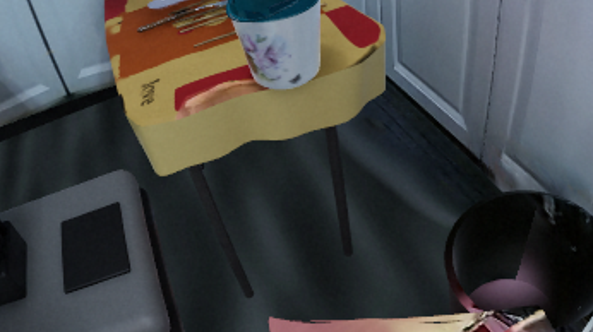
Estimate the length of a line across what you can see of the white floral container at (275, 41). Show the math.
Real size ≈ 10.9 cm
Edge pixels: (231, 22), (320, 23)
Apparent size = √((320 - 231)² + (23 - 22)²) = 89 px
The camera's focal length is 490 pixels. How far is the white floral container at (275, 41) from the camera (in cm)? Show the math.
Distance = focal length × real size / apparent size = 490 × 10.9 / 89 = 60.0 cm
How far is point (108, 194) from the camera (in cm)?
101.1
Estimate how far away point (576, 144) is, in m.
0.763
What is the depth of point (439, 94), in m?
1.150
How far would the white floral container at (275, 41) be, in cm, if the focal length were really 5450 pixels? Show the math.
Distance = focal length × real size / apparent size = 5450 × 10.9 / 89 = 667.5 cm
